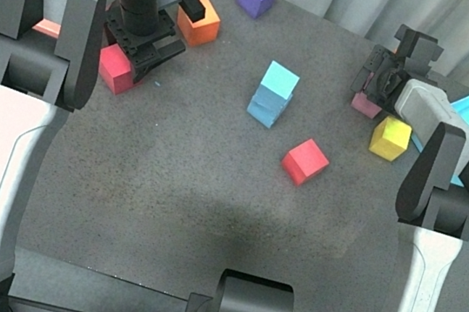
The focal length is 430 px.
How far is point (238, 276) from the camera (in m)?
0.382
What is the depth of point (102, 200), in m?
0.762
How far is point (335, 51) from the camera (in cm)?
101.3
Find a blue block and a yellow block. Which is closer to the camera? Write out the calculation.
Blue block: at (275, 74), depth ≈ 80.0 cm
Yellow block: at (384, 137), depth ≈ 90.2 cm
Comparison: 80.0 < 90.2
Closer: blue block
